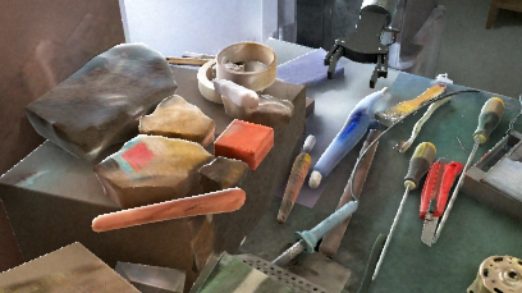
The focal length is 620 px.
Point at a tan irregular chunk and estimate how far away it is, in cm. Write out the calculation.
Location: (177, 122)
Edge pixels: (152, 113), (214, 127)
Apparent size = √((214 - 152)² + (127 - 113)²) = 64 px
Real size ≈ 8.7 cm
Distance = focal length × real size / apparent size = 620 × 8.7 / 64 = 84.3 cm
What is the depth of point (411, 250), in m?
0.89
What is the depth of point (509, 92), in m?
2.61
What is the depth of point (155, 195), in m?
0.74
